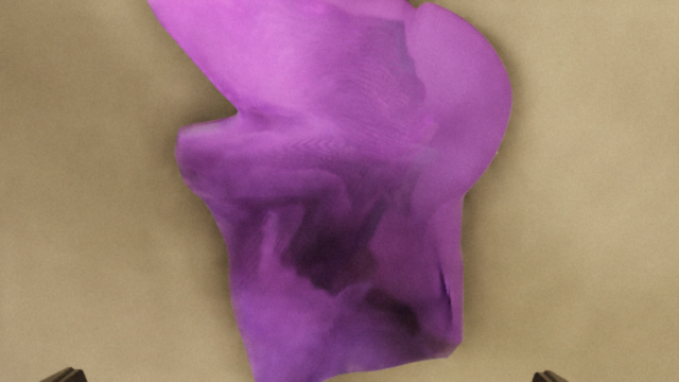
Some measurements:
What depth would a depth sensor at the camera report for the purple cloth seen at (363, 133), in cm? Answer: approx. 16.0 cm
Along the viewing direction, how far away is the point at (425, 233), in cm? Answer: approx. 17.4 cm
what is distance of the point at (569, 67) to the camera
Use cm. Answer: approx. 16.5 cm
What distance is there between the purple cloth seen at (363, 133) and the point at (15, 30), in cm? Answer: approx. 7.8 cm
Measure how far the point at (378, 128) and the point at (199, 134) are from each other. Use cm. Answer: approx. 3.9 cm
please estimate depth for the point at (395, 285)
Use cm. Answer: approx. 18.4 cm
